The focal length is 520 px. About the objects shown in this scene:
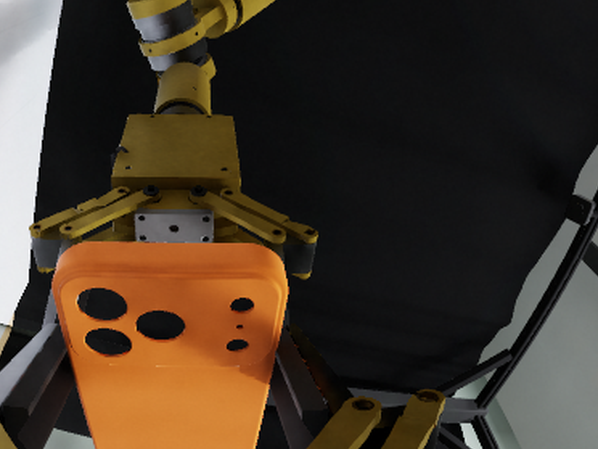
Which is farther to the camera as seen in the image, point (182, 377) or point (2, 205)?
point (2, 205)

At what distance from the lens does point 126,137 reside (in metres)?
0.346

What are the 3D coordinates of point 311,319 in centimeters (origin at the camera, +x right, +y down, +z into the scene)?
(4.6, 31.8, 172.3)

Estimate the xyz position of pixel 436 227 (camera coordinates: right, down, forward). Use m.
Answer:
(0.428, 0.018, 1.575)

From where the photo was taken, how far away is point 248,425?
211mm

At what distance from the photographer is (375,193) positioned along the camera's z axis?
4.895ft

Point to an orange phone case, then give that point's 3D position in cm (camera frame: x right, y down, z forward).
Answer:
(196, 407), at (-3.8, 7.5, 19.7)

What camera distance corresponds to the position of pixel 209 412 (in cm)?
20.0

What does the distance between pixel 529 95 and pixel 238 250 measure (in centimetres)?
145.9

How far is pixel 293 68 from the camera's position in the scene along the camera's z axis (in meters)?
1.326

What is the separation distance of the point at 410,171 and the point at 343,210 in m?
0.227

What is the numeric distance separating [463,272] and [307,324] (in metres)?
0.547

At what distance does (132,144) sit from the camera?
1.115 ft

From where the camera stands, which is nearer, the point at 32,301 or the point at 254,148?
the point at 254,148

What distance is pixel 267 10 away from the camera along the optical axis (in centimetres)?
122.1

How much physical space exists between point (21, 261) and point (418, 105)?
1133 millimetres

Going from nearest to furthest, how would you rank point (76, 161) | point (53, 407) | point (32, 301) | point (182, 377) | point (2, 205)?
point (53, 407) → point (182, 377) → point (2, 205) → point (76, 161) → point (32, 301)

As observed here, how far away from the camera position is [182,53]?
47.1cm
